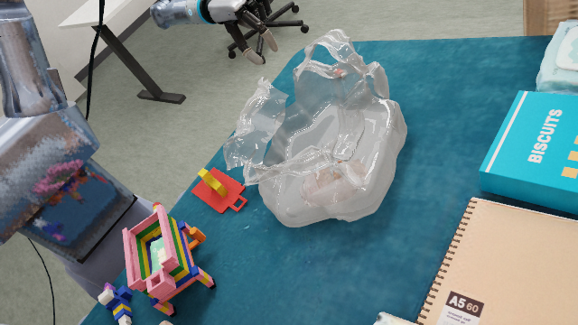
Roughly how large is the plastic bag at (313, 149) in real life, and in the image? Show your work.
Physical span ≈ 29.7 cm
Opposite edges: (263, 201), (385, 75)
Span in pixels = sqrt((385 - 263)^2 + (201 - 75)^2) = 175 px
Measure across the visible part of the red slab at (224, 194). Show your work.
Physical span ≈ 11.1 cm
Opposite edges: (197, 174), (241, 207)
Span in pixels = sqrt((241 - 197)^2 + (207 - 174)^2) = 55 px
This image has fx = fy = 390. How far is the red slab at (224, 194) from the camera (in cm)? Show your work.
Distance from the camera = focal length * physical span / span in pixels = 390 * 11.1 / 55 = 78.7 cm
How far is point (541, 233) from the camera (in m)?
0.473
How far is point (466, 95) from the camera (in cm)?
68.1
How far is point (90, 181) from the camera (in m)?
0.814
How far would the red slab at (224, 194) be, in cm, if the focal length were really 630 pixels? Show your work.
Distance from the camera = focal length * physical span / span in pixels = 630 * 11.1 / 55 = 127.1 cm
